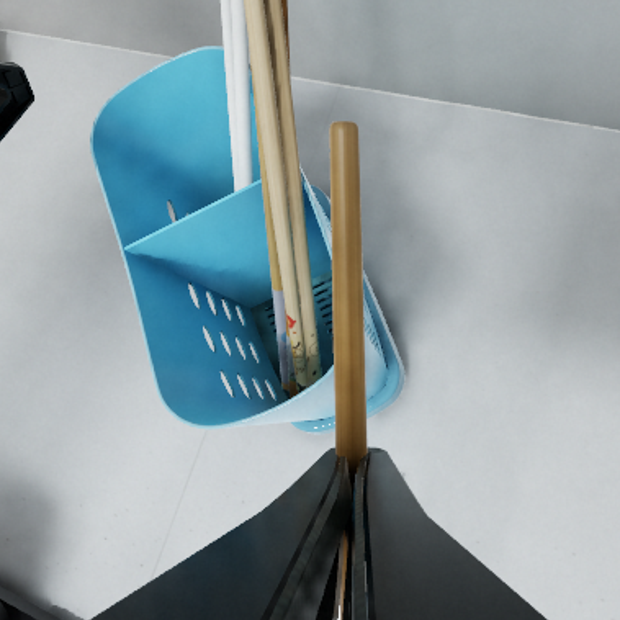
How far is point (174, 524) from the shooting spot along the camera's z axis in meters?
0.322

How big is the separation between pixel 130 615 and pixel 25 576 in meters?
0.388

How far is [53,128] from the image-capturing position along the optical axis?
1.472 ft

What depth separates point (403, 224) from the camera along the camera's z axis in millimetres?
323

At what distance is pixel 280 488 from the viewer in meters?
0.304

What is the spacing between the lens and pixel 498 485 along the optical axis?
0.261 m

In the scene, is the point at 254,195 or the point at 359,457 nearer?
the point at 359,457

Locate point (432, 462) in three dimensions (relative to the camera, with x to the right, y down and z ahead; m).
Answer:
(0.075, 0.093, 0.277)

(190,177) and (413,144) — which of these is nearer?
(190,177)

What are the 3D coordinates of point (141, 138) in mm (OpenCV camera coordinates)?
(-80, -83, 261)

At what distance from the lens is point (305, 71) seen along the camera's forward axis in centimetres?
37.0

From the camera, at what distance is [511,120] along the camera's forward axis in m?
0.317

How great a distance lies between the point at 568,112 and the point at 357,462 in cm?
30.1

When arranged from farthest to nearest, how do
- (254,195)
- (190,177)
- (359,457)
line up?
(190,177), (254,195), (359,457)

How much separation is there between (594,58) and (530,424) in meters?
0.205

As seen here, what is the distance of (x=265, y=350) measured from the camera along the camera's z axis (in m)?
0.310

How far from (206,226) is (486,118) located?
0.695 feet
